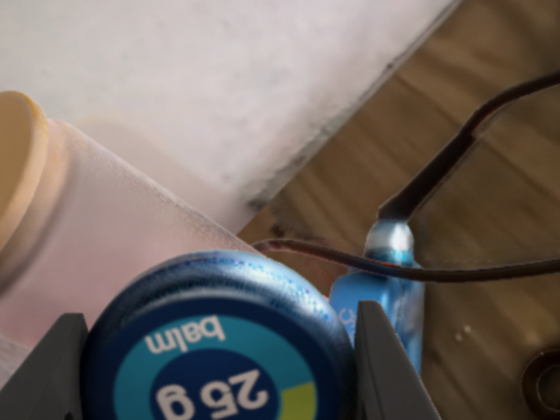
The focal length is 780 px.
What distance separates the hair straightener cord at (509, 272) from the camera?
28.6 centimetres

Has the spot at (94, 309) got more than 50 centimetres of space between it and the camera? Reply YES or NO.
NO

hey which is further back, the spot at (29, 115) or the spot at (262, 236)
the spot at (262, 236)

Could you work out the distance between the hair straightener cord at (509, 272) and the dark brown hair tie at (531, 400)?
4.8 centimetres

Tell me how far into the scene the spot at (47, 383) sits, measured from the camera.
10.7 centimetres

